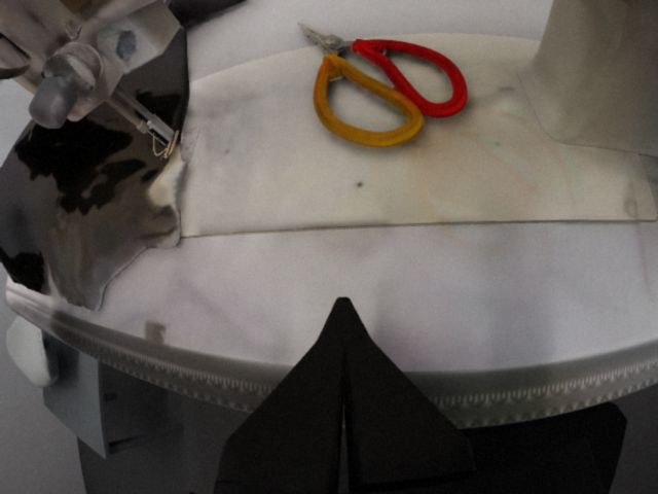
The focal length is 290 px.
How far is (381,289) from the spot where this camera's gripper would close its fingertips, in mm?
42

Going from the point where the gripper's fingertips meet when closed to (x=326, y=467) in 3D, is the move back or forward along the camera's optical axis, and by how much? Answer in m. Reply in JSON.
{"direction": "back", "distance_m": 0.077}

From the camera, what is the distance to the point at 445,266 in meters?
0.14

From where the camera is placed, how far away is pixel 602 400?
9.4 cm

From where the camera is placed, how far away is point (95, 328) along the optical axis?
19.7 cm

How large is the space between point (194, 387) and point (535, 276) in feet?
0.71

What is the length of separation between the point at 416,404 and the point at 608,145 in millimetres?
223

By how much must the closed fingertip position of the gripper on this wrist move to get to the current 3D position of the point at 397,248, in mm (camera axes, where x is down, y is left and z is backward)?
(-24, -31, -40)

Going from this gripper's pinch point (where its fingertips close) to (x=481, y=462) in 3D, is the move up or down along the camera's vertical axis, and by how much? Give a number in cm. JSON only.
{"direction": "down", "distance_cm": 47.1}

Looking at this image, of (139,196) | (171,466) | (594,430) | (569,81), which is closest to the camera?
(569,81)

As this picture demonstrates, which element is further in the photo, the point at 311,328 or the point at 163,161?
the point at 163,161

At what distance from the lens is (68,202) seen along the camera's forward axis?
179 mm

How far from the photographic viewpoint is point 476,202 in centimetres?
14.6

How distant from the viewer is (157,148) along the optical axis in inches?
8.75

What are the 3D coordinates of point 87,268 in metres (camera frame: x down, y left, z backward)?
(0.019, 0.216, -0.192)

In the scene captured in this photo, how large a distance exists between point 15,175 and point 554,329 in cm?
50.4

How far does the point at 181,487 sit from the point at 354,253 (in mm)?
1432

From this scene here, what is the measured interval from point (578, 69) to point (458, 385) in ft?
0.63

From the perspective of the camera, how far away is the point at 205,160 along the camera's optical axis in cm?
20.5

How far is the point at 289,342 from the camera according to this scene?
153 millimetres

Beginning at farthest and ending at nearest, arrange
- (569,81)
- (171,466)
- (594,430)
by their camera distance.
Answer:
1. (171,466)
2. (594,430)
3. (569,81)

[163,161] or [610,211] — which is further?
[163,161]

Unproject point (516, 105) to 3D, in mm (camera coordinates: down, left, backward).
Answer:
(-99, -132, -154)

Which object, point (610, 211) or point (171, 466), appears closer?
point (610, 211)

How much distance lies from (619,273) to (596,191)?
54 millimetres

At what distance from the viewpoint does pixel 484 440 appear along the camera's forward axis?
0.47 m

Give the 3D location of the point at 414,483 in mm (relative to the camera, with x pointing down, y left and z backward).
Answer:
(39, -14, -34)
